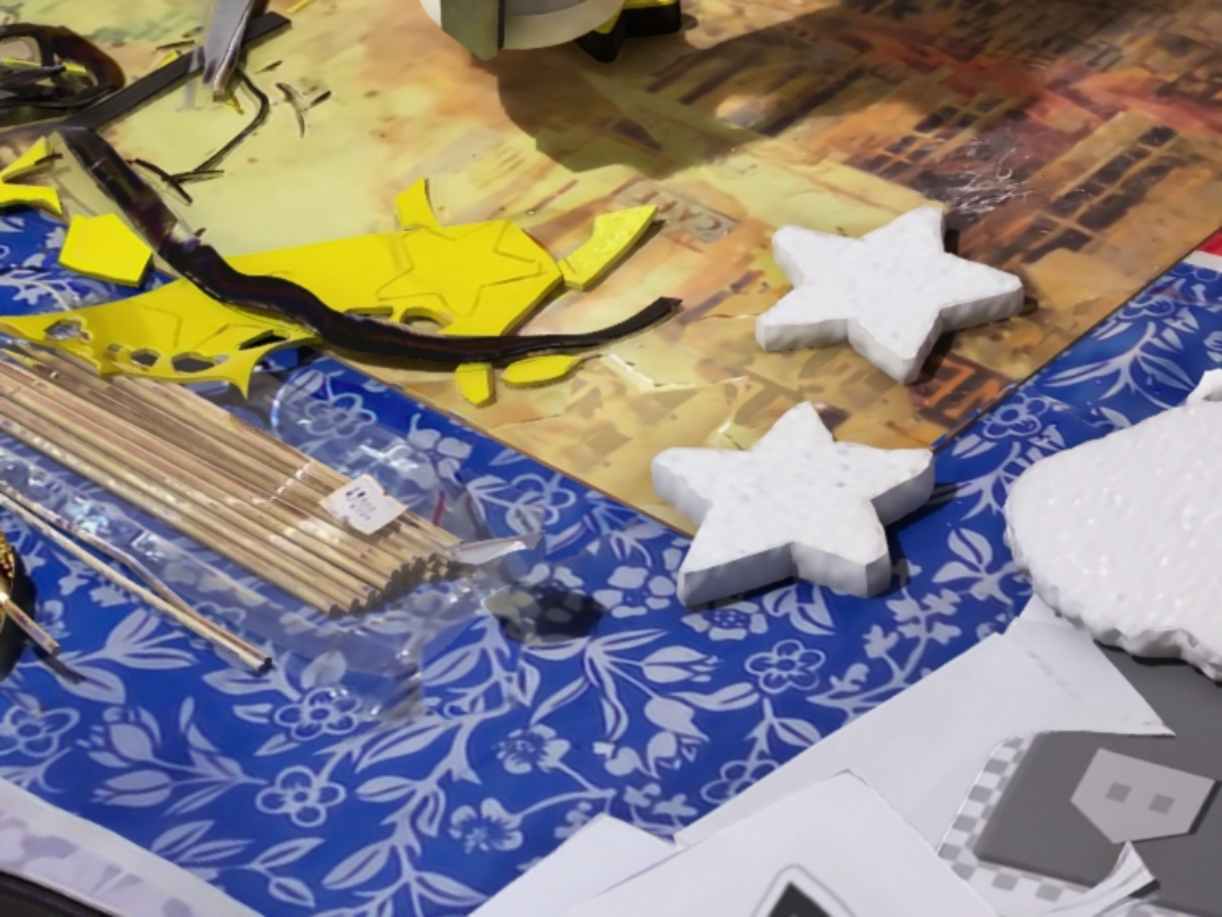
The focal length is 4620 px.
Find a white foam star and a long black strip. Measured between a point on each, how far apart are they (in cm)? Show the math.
White foam star: pixel (793, 515), depth ≈ 127.3 cm
Long black strip: pixel (113, 174), depth ≈ 143.6 cm
Offset in the image plane ≈ 23.0 cm
Depth offset = 143.6 - 127.3 = 16.3 cm
Distance = sqrt(offset in the image plane^2 + depth offset^2) = sqrt(23.0^2 + 16.3^2) = 28.2 cm
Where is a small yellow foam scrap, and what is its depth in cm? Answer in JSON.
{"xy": [614, 238], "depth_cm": 140.1}
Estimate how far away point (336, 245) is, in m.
1.41
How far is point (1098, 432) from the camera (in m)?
1.32
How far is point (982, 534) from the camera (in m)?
1.28
